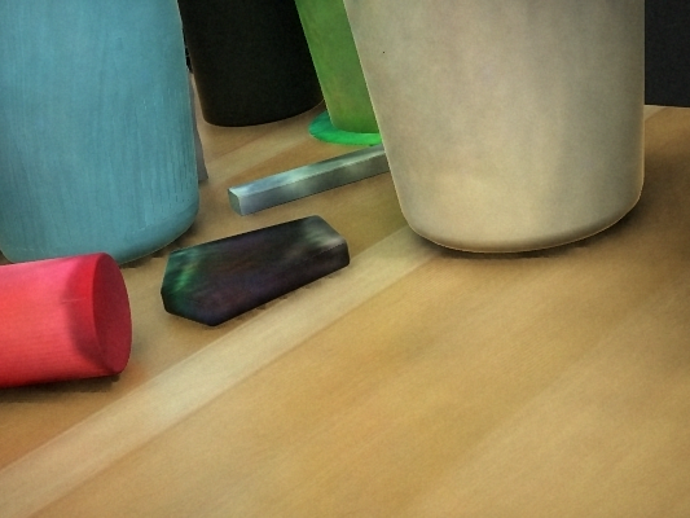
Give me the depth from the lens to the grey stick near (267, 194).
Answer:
About 47.5 cm.
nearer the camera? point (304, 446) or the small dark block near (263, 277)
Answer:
Should be point (304, 446).
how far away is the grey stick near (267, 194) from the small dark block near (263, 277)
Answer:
About 8.8 cm.
